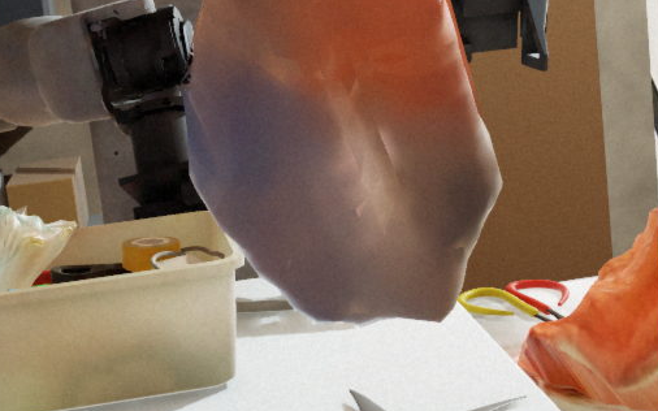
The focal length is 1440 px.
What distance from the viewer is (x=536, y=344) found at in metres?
1.013

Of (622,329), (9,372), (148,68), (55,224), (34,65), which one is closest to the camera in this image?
(9,372)

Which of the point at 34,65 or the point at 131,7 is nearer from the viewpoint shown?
the point at 131,7

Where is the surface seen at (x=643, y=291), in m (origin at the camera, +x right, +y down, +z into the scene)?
(0.213, 0.059, 0.980)

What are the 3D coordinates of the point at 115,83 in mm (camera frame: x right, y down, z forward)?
(-175, -100, 1178)

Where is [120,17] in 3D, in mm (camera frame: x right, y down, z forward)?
(-171, -154, 1179)

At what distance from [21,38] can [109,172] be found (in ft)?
0.763

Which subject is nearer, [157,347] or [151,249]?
[157,347]

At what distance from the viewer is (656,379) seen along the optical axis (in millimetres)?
920

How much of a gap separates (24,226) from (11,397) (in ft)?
0.466

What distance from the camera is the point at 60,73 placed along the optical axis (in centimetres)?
124.6

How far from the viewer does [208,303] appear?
923mm

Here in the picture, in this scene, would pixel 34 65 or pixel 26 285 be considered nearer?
pixel 26 285

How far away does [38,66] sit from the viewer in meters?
1.282

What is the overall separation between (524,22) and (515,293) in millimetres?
231

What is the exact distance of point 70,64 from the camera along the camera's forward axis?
1229 millimetres

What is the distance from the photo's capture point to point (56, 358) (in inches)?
36.01

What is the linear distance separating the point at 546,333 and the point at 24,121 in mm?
615

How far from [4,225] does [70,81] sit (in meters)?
0.266

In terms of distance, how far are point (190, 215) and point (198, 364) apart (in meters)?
0.185

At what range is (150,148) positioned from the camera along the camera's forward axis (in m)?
1.138

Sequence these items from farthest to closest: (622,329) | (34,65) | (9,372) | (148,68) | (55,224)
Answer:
(34,65) > (148,68) > (55,224) > (622,329) > (9,372)

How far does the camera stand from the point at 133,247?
3.399ft
